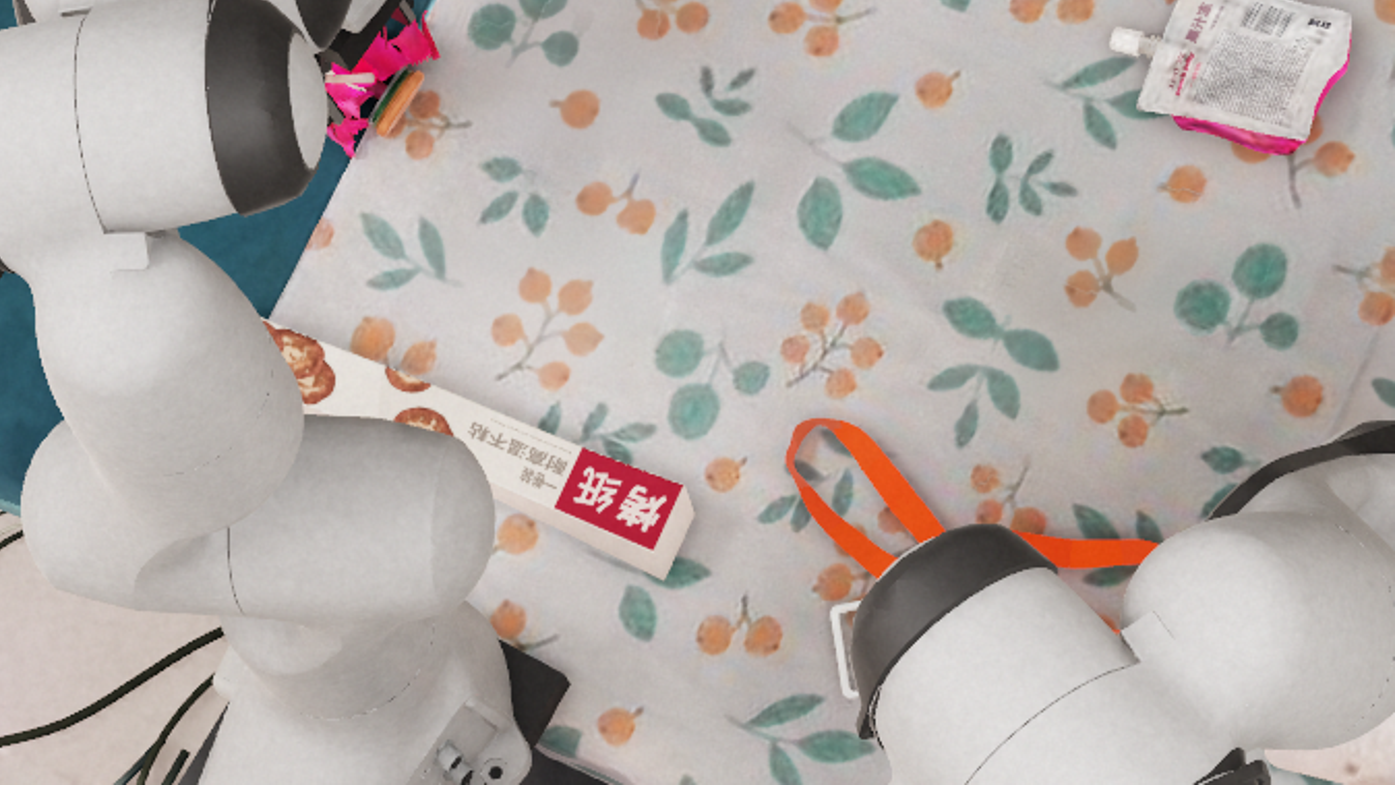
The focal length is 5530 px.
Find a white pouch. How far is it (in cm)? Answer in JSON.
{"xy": [1265, 61], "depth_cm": 330.4}
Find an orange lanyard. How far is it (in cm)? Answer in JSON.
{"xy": [882, 475], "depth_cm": 326.3}
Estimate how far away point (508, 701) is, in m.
3.23
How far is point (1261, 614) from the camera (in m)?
2.46
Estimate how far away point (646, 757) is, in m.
3.23
